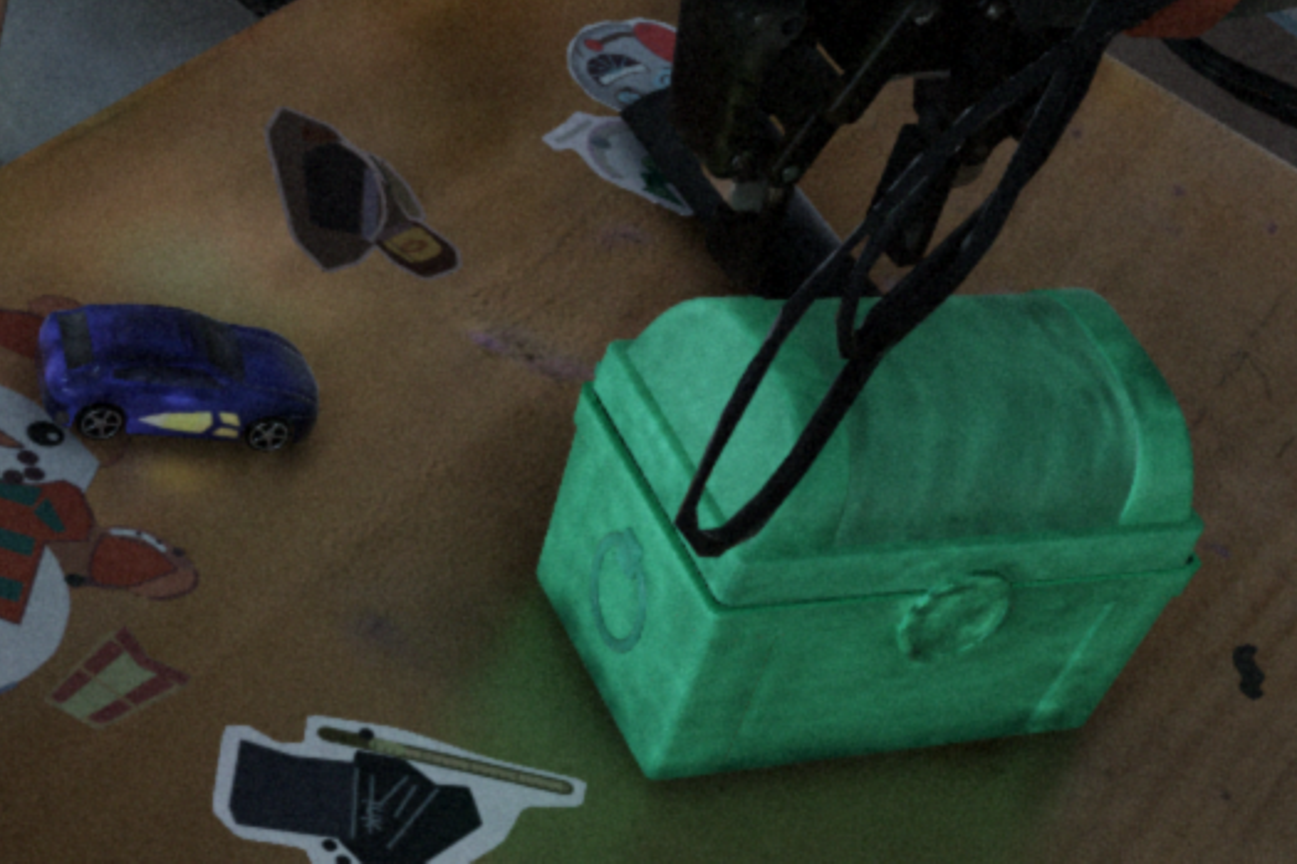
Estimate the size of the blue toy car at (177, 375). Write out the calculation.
True size ≈ 6.9 cm
Edge pixels: (35, 365), (318, 386)
Size in pixels = √((318 − 35)² + (386 − 365)²) = 284 px
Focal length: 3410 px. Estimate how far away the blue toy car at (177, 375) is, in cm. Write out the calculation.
Distance = focal length × true size / size in pixels = 3410 × 6.9 / 284 = 82.8 cm
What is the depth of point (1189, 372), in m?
1.010
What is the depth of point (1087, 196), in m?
1.067
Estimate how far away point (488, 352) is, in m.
0.898
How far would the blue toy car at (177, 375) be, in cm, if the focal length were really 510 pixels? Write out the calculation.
Distance = focal length × true size / size in pixels = 510 × 6.9 / 284 = 12.4 cm
